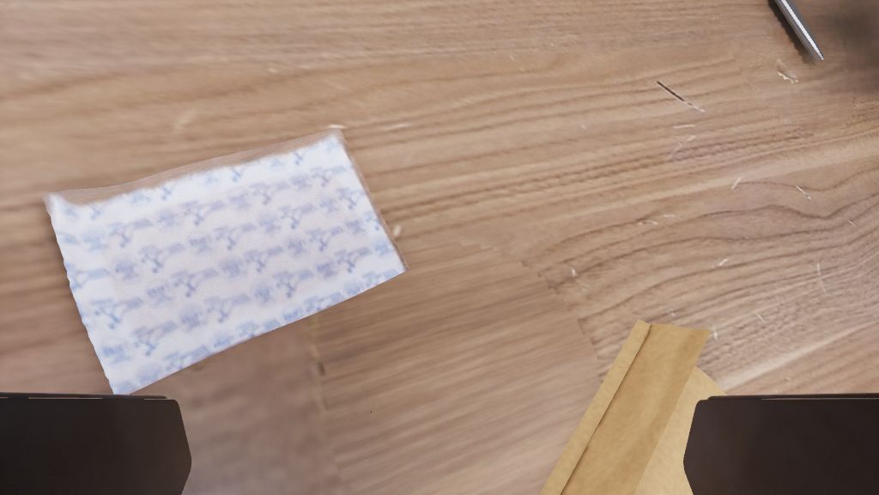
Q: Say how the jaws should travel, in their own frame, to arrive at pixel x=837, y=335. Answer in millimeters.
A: Measured from the fingertips in the gripper's own frame, pixel x=837, y=335 lies 237 millimeters to the right, 197 millimeters down and 281 millimeters forward.
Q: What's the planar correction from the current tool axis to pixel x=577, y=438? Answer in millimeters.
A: To center pixel x=577, y=438 on the tool axis, the gripper moves 61 millimeters to the right and 167 millimeters down.
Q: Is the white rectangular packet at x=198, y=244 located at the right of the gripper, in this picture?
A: no
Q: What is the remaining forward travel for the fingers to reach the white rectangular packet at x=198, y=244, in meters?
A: Ignoring sideways offset, the white rectangular packet at x=198, y=244 is ahead of the fingertips along the tool axis by 0.165 meters.
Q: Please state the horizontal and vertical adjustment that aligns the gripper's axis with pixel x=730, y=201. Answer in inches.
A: The sideways and vertical offset from the gripper's axis to pixel x=730, y=201 is 6.8 inches to the right and 5.0 inches down.
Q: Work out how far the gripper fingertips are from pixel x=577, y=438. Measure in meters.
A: The distance from the fingertips to pixel x=577, y=438 is 0.243 meters.
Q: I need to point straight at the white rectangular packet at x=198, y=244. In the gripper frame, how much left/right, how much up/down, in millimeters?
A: To center the white rectangular packet at x=198, y=244 on the tool axis, the gripper moves 89 millimeters to the left and 68 millimeters down.
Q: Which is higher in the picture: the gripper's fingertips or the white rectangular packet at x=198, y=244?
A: In the picture, the white rectangular packet at x=198, y=244 appears higher than the gripper's fingertips.
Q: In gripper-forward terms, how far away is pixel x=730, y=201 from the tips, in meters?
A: In the pointing direction, the distance still to close between the jaws and pixel x=730, y=201 is 0.318 meters.
